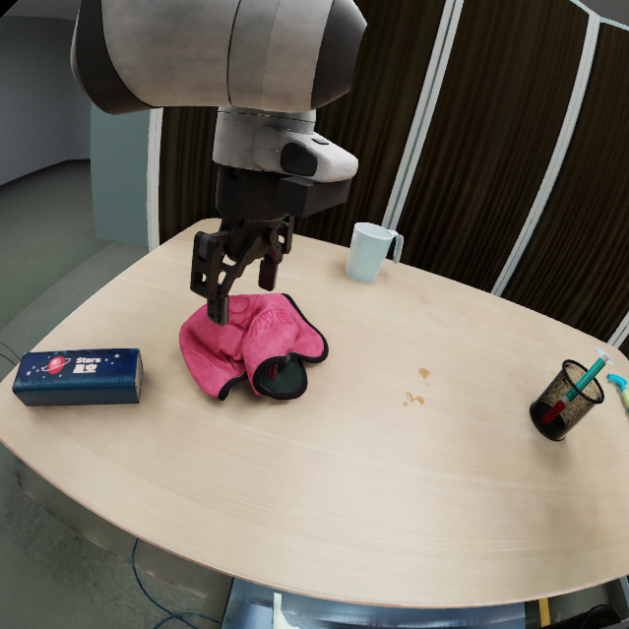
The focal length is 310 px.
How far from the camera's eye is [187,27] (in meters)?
0.100

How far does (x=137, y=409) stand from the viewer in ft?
0.960

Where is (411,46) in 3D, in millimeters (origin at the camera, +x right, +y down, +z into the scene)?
(276, -803, 662)

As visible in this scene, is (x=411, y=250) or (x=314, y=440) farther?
(x=411, y=250)

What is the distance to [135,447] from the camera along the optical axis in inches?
10.13

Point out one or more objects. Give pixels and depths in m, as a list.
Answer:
- black mesh pen holder [573,404]: 0.317 m
- dark blue glasses case [50,372]: 0.253 m
- light blue mug [365,239]: 0.558 m

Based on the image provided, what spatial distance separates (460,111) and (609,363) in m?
0.872

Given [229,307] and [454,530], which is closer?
[454,530]

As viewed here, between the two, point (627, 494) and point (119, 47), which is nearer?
point (119, 47)

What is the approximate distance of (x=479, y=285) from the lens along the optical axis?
109.6 cm

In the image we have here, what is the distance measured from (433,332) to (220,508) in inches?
17.18

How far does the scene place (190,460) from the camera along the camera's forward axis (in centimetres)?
26.3

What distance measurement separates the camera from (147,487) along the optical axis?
0.748ft

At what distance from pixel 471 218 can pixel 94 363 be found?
3.621ft

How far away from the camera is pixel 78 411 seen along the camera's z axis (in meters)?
0.267

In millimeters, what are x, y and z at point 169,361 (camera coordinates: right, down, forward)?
(-181, 56, 359)

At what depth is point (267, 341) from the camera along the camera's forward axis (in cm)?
33.2

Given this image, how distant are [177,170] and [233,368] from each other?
20.31 inches
